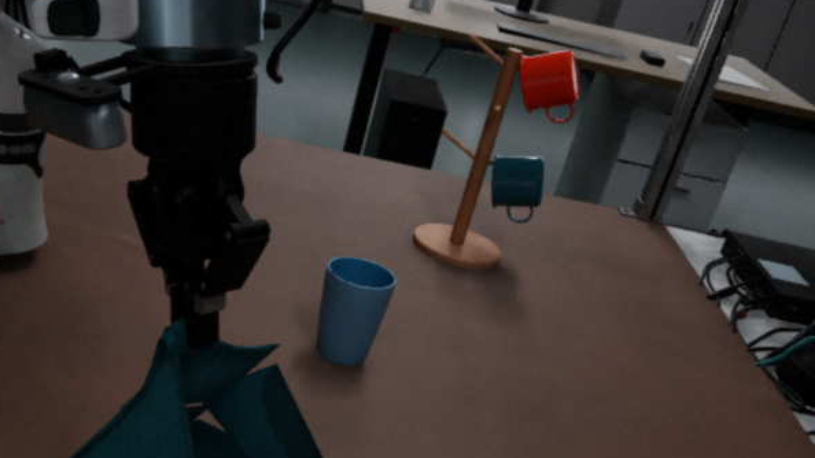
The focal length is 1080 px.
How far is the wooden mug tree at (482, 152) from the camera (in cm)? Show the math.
Actual span ≈ 30.8 cm
Edges: (451, 265), (512, 48)
Span in the image = √((512 - 451)² + (265 - 48)²) = 225 px
Depth = focal length × actual span / span in the image = 1080 × 30.8 / 225 = 147.8 cm
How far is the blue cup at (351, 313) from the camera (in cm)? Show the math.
Actual span ≈ 12.5 cm
Edges: (338, 364), (365, 259)
Span in the image = √((365 - 338)² + (364 - 259)²) = 108 px
Depth = focal length × actual span / span in the image = 1080 × 12.5 / 108 = 125.0 cm
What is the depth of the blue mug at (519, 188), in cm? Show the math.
Actual span ≈ 6.9 cm
Edges: (491, 187), (541, 190)
Span in the image = √((541 - 491)² + (190 - 187)²) = 50 px
Depth = focal length × actual span / span in the image = 1080 × 6.9 / 50 = 149.0 cm
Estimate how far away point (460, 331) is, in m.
1.363
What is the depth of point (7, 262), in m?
1.268
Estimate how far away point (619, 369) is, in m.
1.361
